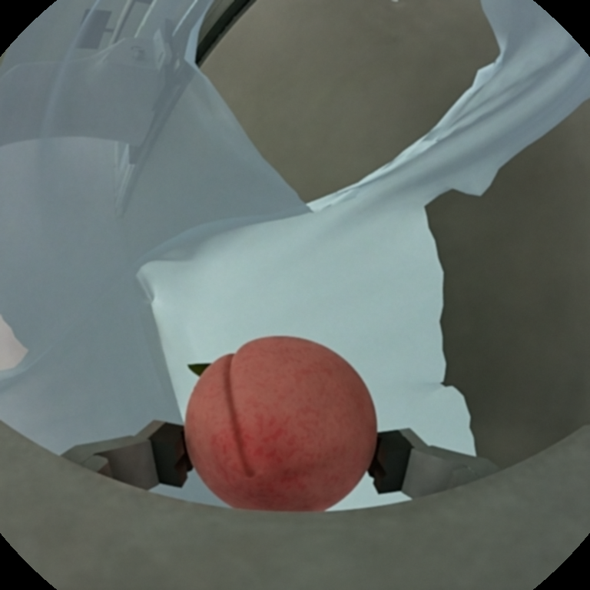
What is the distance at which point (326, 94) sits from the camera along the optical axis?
0.110 meters

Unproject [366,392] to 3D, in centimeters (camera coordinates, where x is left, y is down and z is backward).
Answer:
(-2.3, 3.1, -7.8)

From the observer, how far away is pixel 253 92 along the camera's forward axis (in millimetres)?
144

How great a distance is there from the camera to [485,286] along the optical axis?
0.084 m

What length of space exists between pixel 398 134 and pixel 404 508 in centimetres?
12.6

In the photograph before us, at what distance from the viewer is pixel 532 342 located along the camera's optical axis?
72 mm

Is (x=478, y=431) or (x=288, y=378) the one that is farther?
(x=478, y=431)

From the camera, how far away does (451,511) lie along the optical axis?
27 millimetres

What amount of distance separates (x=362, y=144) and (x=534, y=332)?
11.1 cm

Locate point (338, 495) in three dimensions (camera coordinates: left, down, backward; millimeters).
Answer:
(-13, 59, -60)

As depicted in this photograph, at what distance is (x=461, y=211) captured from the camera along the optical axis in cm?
8.4

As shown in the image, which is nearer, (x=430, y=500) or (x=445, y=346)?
(x=430, y=500)

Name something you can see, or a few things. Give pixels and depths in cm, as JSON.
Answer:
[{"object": "pink fake peach", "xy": [311, 438], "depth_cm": 5.7}]

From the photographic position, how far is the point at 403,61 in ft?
0.258

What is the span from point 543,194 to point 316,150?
0.360 feet

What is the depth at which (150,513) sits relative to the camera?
2.6 cm

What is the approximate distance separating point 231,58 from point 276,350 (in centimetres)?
23.3
